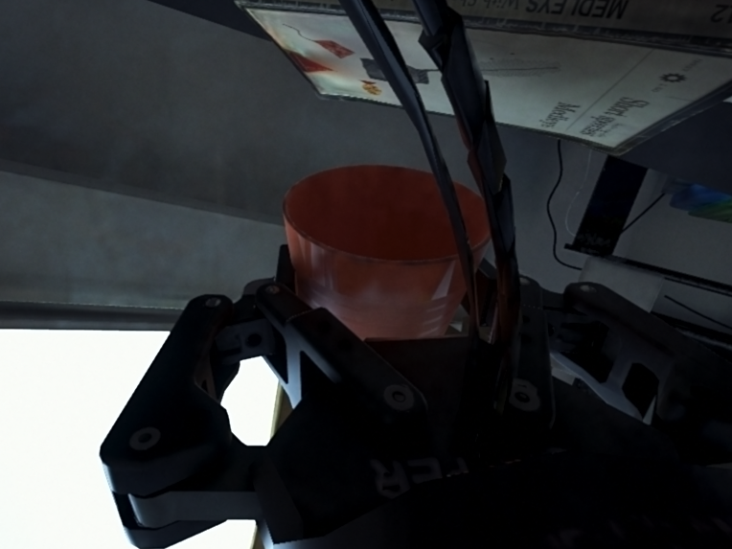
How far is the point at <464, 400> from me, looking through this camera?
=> roughly 0.078m
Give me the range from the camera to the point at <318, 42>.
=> roughly 0.160m
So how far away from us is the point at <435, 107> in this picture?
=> roughly 0.213m
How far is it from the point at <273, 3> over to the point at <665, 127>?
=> roughly 0.168m
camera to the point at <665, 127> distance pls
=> roughly 0.167m
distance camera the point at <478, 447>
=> roughly 0.074m
